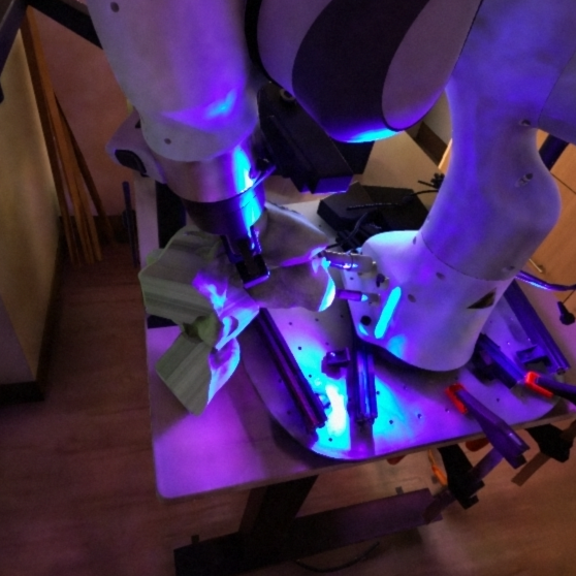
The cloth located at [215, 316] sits 42.7 centimeters from the camera.
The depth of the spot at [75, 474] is 110.3 centimeters.
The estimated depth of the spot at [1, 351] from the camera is 103.9 centimeters.
